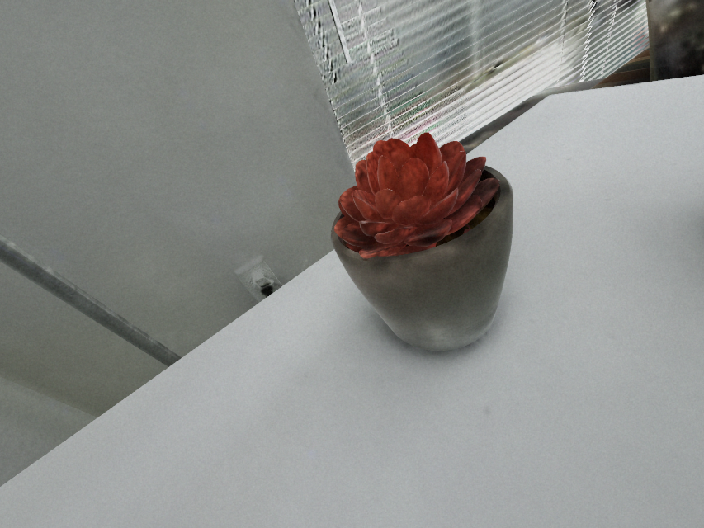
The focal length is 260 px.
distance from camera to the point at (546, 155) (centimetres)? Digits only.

18.4

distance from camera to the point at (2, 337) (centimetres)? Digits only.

38.1

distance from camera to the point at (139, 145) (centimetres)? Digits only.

38.7

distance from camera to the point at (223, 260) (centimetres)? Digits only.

52.3

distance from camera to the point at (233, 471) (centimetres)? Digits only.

9.7

